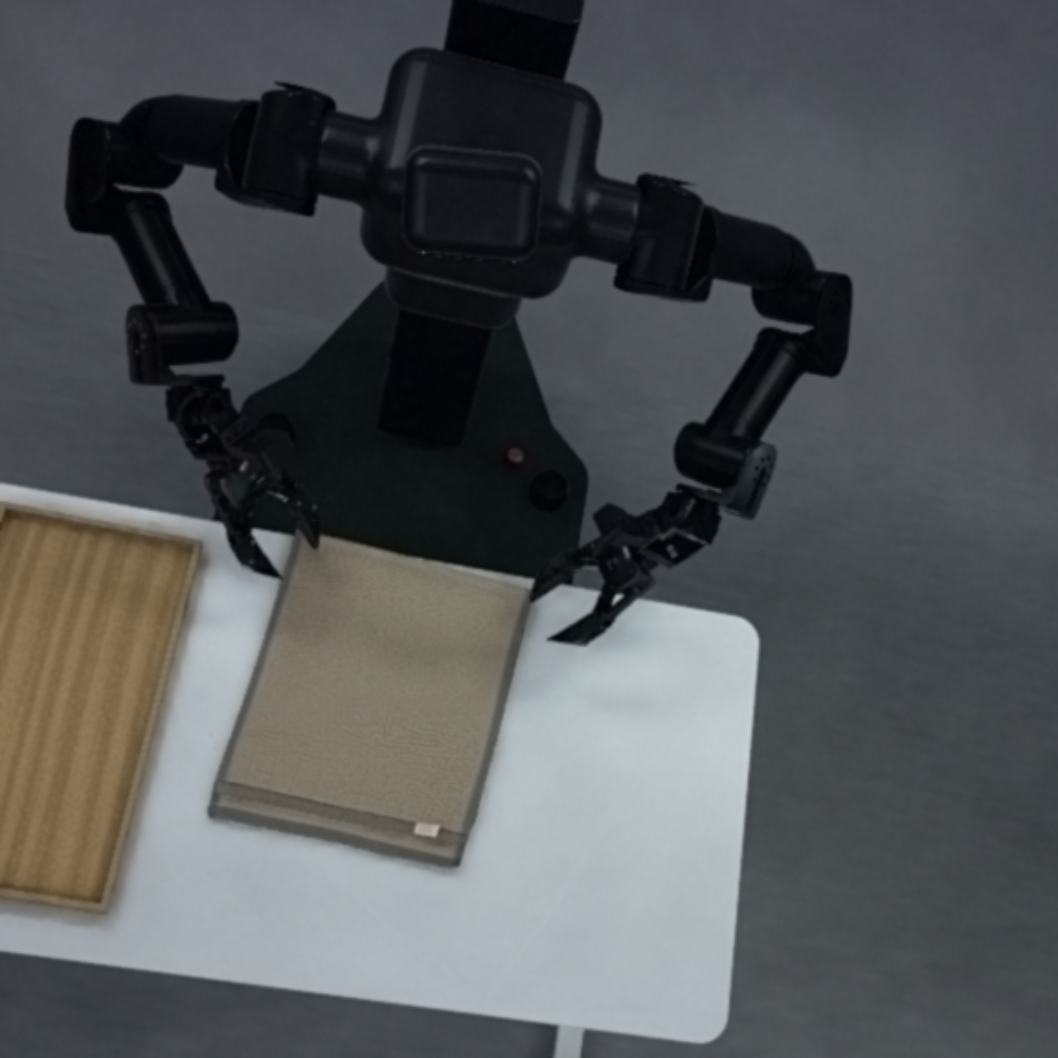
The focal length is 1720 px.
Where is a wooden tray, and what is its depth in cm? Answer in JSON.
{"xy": [175, 636], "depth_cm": 223.6}
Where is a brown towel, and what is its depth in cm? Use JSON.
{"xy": [405, 697], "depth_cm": 229.7}
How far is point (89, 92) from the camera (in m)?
3.43
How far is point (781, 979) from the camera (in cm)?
309.9
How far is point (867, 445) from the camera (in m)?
3.58
